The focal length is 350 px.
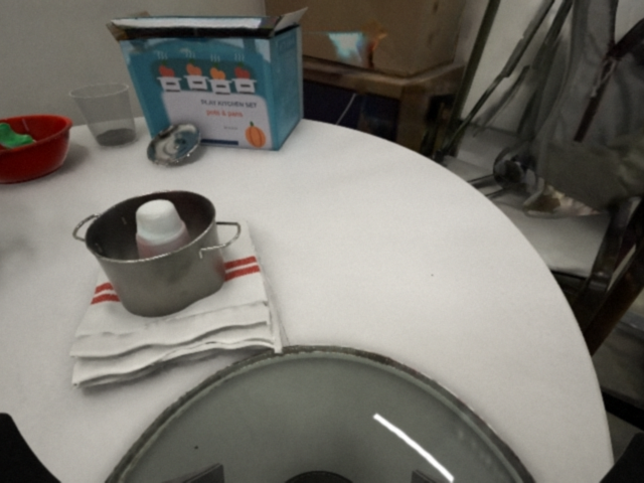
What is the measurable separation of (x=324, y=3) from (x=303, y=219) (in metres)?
0.803

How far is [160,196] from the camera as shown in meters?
0.302

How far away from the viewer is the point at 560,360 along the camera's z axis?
26.5cm

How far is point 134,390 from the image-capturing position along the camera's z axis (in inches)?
9.49

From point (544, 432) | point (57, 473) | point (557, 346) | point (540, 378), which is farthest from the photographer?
point (557, 346)

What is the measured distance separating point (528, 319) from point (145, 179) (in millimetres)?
496

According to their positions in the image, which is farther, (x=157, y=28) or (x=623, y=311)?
(x=623, y=311)

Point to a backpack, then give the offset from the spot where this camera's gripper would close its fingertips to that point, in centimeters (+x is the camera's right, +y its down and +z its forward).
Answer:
(642, 90), offset (51.9, -33.8, 44.3)

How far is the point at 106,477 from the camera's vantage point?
0.653 feet

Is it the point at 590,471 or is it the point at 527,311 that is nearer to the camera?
the point at 590,471

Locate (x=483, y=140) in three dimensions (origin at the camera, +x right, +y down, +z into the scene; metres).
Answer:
(0.464, -0.292, 1.020)

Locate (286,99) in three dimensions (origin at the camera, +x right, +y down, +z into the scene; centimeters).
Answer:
(-6.1, -23.9, 58.4)

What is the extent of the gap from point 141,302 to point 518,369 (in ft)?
0.926

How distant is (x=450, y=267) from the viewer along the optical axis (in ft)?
1.140

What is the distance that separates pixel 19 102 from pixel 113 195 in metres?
0.542

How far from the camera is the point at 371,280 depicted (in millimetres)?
332

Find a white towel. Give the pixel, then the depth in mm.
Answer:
(242, 300), 277 mm

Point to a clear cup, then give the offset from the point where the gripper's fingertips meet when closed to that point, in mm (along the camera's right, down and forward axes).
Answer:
(114, 102), offset (-331, -316, 409)

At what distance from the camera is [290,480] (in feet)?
0.559

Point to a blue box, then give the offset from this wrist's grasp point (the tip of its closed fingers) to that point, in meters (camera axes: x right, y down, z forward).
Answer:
[164, 55], offset (-0.233, -0.370, 0.373)

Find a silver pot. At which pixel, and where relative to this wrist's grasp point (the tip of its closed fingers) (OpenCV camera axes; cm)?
(206,277), offset (-8.9, -6.5, 13.4)

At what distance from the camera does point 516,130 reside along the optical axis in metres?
0.871
